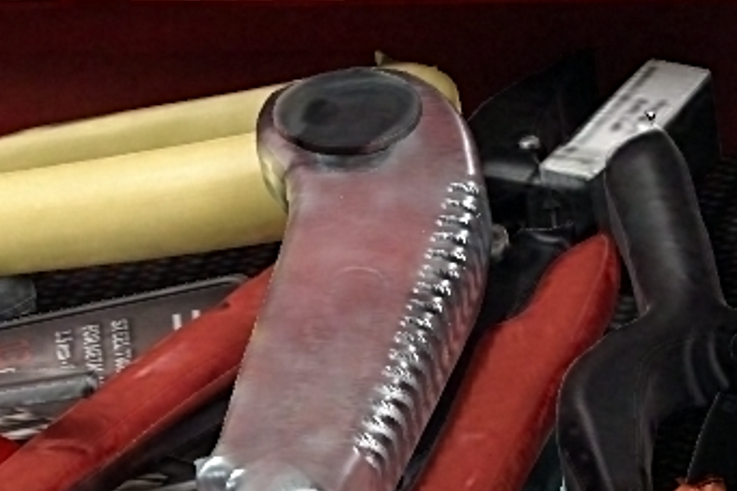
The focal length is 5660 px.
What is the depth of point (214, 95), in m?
1.06
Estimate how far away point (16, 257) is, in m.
1.00
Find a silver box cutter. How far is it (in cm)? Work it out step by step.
Pixel: (365, 384)
Edges: (252, 334), (452, 370)
Apparent span = sqrt((452 - 252)^2 + (370 - 334)^2) = 203 px
Real span: about 3.3 cm
Distance from the camera = focal length * real span / apparent span = 5660 * 3.3 / 203 = 92.0 cm
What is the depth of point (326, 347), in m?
0.91
